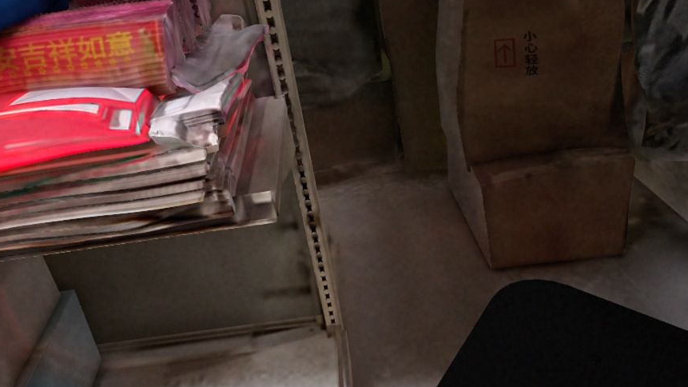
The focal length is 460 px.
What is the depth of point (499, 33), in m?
0.98
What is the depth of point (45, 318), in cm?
83.1
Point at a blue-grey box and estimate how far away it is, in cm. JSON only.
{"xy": [56, 366], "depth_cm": 80.8}
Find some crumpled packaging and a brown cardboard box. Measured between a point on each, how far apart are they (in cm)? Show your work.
Crumpled packaging: pixel (210, 97), depth ≈ 45.0 cm
Brown cardboard box: pixel (518, 75), depth ≈ 99.8 cm
Offset across the image ≈ 55.7 cm
Depth offset = 99.8 - 45.0 = 54.8 cm
Straight-line distance = √(offset across the image² + depth offset²) = √(55.7² + 54.8²) = 78.1 cm
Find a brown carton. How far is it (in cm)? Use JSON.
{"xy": [526, 194], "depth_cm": 106.3}
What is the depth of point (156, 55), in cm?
44.2
